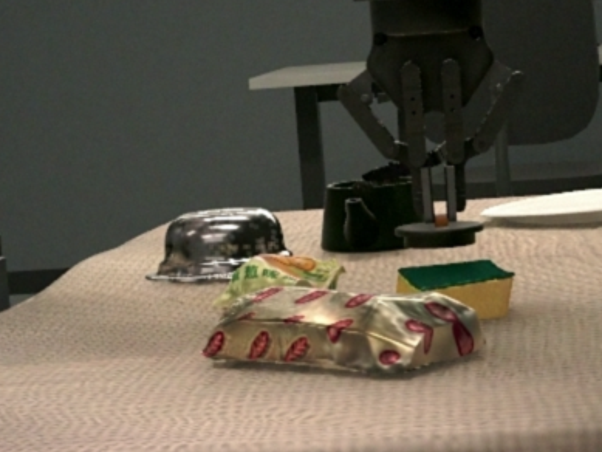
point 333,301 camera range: 1.30 metres
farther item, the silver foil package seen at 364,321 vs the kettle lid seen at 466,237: The kettle lid
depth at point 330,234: 1.86 metres
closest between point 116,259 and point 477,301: Point 477,301
